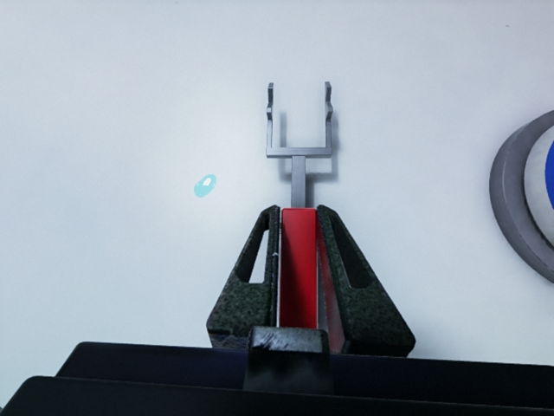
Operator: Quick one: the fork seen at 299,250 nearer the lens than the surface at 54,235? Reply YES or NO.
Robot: YES.
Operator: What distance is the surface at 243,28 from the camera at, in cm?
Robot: Approximately 17.9 cm.
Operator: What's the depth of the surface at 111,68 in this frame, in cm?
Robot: Approximately 17.9 cm.
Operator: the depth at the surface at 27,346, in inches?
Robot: Approximately 5.6 in.
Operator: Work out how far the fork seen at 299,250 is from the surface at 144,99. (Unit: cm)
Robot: Approximately 16.3 cm.
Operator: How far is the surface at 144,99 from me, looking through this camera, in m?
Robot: Approximately 0.172 m.
